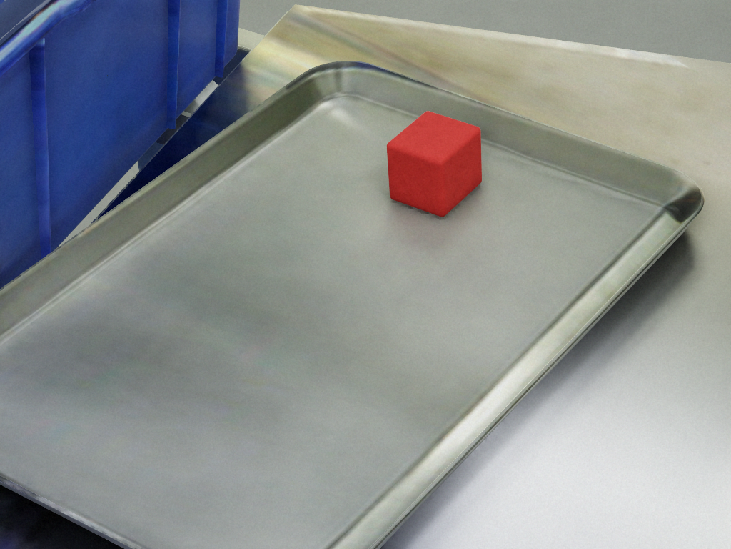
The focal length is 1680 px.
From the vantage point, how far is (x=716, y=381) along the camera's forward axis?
0.78 metres

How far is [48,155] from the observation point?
2.798 feet

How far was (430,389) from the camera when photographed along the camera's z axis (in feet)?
2.57

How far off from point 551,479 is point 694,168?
10.04 inches

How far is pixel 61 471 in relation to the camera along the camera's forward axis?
0.76 metres

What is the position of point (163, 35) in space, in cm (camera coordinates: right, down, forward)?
(-11.5, -13.6, 95.3)

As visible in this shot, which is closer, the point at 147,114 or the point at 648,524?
the point at 648,524

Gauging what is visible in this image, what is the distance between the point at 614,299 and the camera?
2.628 feet

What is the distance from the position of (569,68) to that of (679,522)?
377mm

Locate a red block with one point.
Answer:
(440, 182)

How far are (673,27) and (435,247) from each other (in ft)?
5.63

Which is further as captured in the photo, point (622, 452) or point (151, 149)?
point (151, 149)

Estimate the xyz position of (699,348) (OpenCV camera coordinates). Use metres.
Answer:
(0.159, 0.035, 0.800)

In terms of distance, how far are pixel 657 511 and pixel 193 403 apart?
22.0 cm

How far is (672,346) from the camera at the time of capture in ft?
2.63

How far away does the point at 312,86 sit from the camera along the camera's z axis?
3.237 ft

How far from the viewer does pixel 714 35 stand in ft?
8.11

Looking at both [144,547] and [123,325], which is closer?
[144,547]
